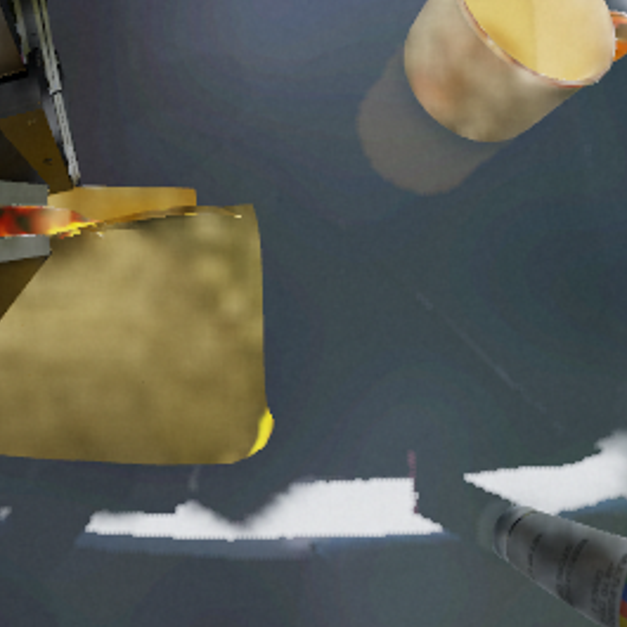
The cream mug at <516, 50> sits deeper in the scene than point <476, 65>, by 2.9 inches.
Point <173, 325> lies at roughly 6.8 inches from the camera.
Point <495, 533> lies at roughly 10.8 inches from the camera.
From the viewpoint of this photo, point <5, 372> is 7.1 inches away.
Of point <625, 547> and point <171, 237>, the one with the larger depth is point <625, 547>.
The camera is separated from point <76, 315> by 6.6 inches.
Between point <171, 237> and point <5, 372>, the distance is 3.5 inches.
